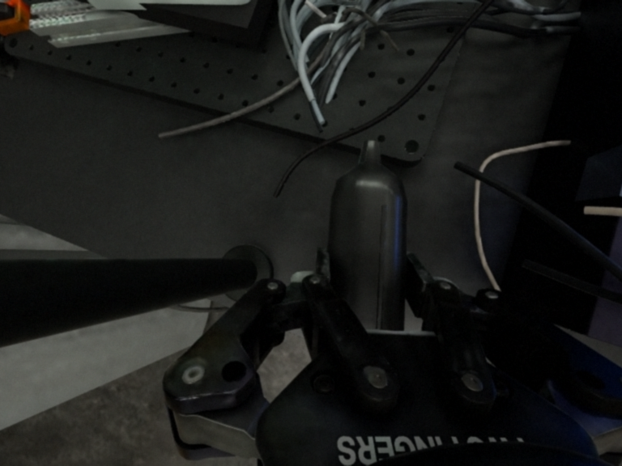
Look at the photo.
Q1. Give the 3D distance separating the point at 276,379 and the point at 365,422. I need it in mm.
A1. About 1106 mm

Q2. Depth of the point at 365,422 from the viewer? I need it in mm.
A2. About 66 mm

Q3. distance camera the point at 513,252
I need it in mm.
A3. About 201 mm

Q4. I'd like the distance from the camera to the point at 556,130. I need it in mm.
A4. About 191 mm

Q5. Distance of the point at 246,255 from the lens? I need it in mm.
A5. About 245 mm

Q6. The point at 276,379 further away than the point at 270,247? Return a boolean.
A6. True

